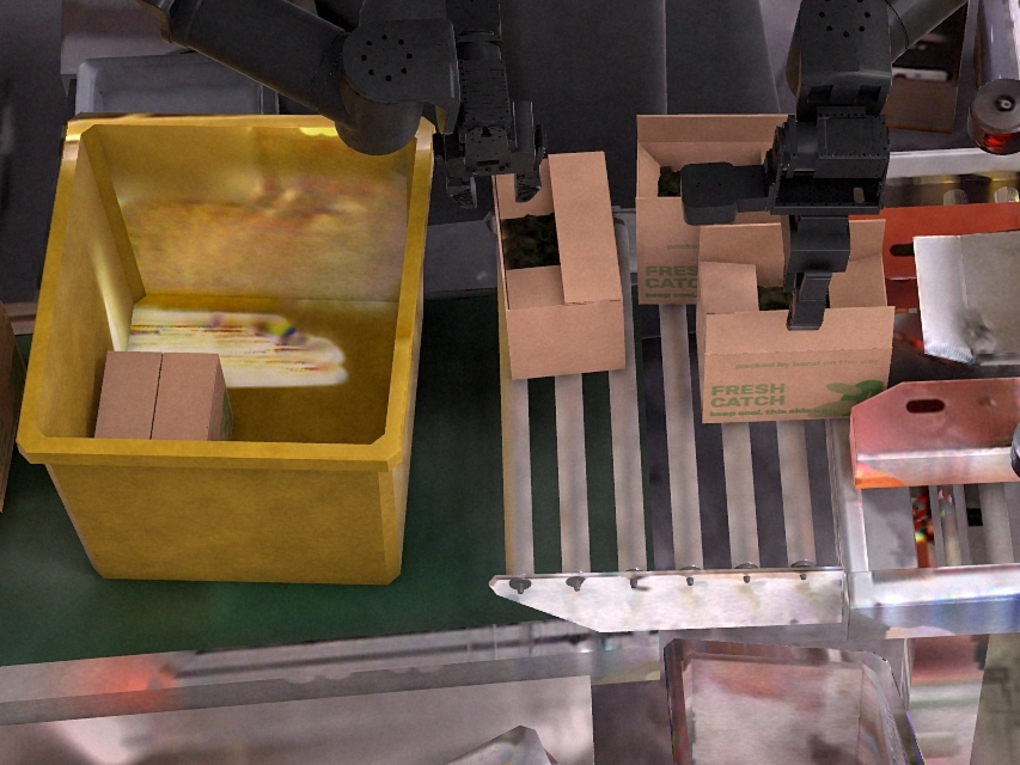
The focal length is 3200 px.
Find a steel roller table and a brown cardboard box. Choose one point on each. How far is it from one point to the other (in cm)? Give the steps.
Steel roller table: at (602, 593), depth ~ 305.4 cm
Brown cardboard box: at (575, 295), depth ~ 304.2 cm
Offset in the image plane ~ 28.5 cm
Depth offset = 305.4 - 304.2 = 1.2 cm
Total distance = sqrt(offset in the image plane**2 + depth offset**2) = sqrt(28.5**2 + 1.2**2) = 28.5 cm
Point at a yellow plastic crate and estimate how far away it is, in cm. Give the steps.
Location: (220, 194)
Edges: (205, 580), (238, 113)
Span in the image = sqrt((238 - 205)**2 + (580 - 113)**2) = 468 px
Physical span ~ 46.5 cm
Distance from the camera = focal length * physical span / span in the image = 3200 * 46.5 / 468 = 317.9 cm
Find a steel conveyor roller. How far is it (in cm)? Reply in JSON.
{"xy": [688, 544], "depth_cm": 303.8}
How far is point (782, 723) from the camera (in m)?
3.36
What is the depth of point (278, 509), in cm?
307.2
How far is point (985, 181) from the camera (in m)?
3.26
